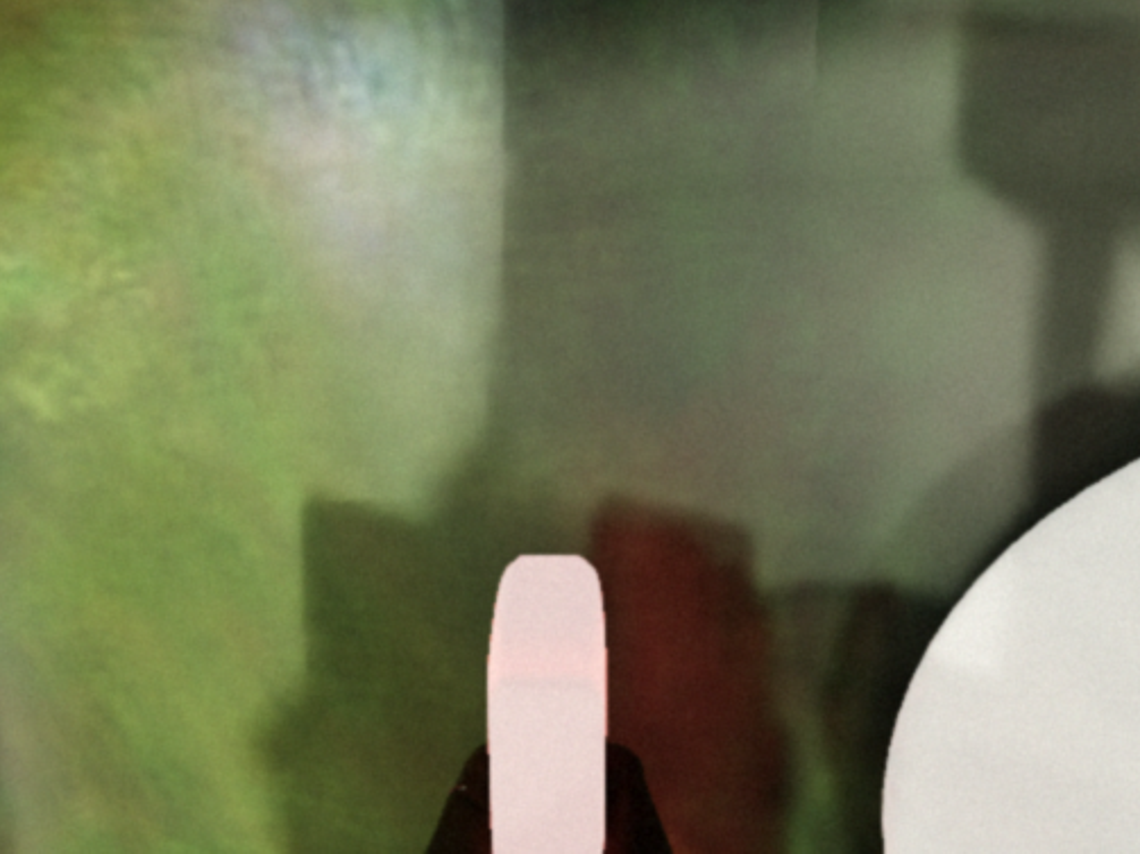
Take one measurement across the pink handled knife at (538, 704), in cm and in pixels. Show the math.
Physical size ≈ 1.0 cm
Opposite edges: (487, 704), (605, 704)
Apparent size = 605 - 487 = 118 px
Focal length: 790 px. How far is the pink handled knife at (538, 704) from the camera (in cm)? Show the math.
Depth = focal length × physical size / apparent size = 790 × 1.0 / 118 = 6.7 cm
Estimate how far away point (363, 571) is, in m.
0.115
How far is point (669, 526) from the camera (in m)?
0.097
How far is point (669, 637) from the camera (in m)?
0.100
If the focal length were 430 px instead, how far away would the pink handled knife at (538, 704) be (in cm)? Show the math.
Depth = focal length × physical size / apparent size = 430 × 1.0 / 118 = 3.6 cm
